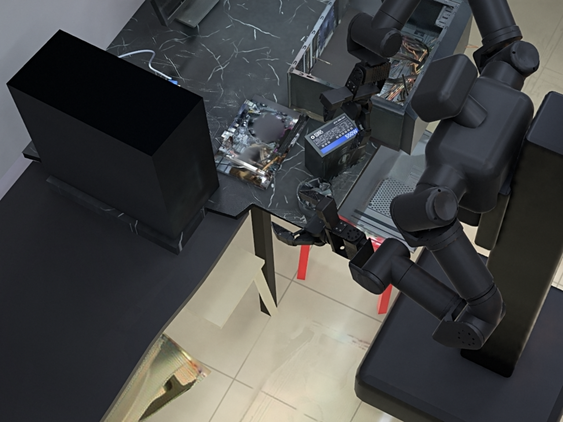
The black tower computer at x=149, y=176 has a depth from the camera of 2.60 metres.
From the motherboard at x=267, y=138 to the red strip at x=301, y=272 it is 0.78 metres.
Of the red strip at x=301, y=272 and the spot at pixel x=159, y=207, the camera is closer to the spot at pixel x=159, y=207.
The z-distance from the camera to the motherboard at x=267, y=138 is 3.01 metres.
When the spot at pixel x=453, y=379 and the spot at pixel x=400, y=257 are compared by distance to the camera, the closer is the spot at pixel x=400, y=257.
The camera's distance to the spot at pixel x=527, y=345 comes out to 3.29 metres.
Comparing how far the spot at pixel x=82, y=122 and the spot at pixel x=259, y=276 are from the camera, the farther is the spot at pixel x=259, y=276.
